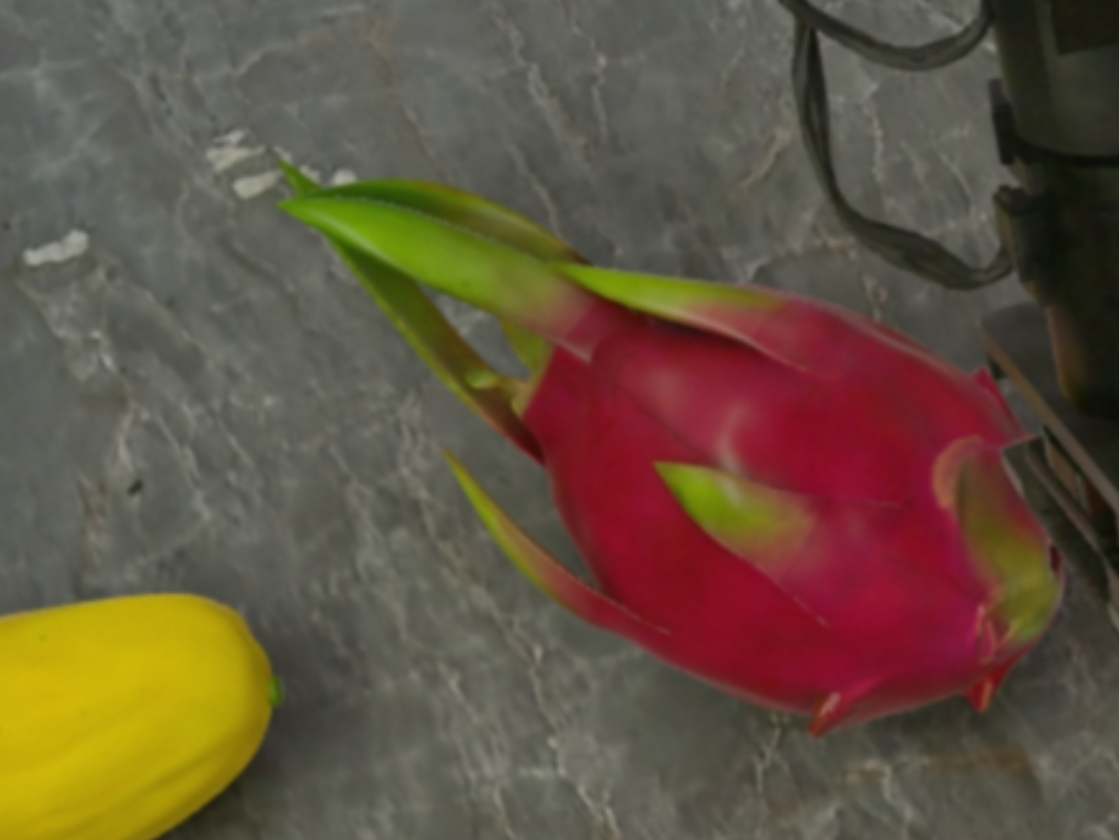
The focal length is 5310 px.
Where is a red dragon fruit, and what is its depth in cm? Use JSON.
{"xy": [818, 480], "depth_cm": 112.3}
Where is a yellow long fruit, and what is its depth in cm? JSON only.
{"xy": [92, 694], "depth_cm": 111.9}
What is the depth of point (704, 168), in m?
1.25
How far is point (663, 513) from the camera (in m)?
1.13
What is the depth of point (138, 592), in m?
1.19
